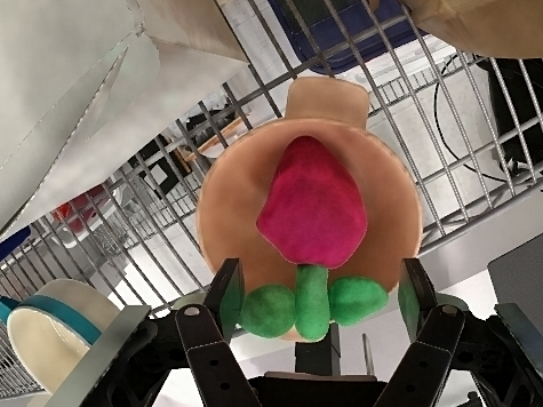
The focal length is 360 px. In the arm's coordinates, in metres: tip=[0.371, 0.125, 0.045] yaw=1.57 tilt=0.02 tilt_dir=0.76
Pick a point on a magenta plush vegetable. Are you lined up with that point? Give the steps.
Magenta plush vegetable: at (317, 197)
Where the gripper would land: (321, 246)
Gap right in the picture ≈ -0.002 m
Gap up in the picture ≈ 0.024 m
Picture right, in the arm's axes = (cos(yaw), sin(yaw)) = (cos(1.57), sin(1.57)) = (0.001, 1.000)
Picture up, in the arm's axes = (-sin(yaw), cos(yaw)) = (-1.000, 0.001)
Move = gap right · picture right + gap up · picture up = -0.002 · (0.001, 1.000) + 0.024 · (-1.000, 0.001) = (-0.024, -0.002) m
Goal = tip + move = (0.371, 0.125) + (-0.024, -0.002) = (0.347, 0.123) m
Distance to move = √((-0.024)² + (-0.002)²) = 0.024 m
Lined up (within 0.02 m)? 0.024 ≥ 0.02, so no
